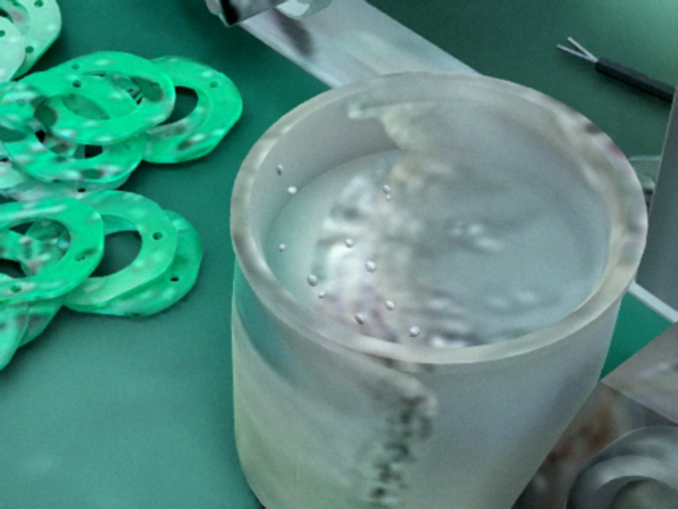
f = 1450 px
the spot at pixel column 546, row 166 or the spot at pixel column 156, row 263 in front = The spot at pixel column 546, row 166.
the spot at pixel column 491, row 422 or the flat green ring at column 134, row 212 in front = The spot at pixel column 491, row 422.
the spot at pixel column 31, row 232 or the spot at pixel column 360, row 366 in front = The spot at pixel column 360, row 366.
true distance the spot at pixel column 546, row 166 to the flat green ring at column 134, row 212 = 133 mm.
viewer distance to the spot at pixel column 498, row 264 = 326 mm.
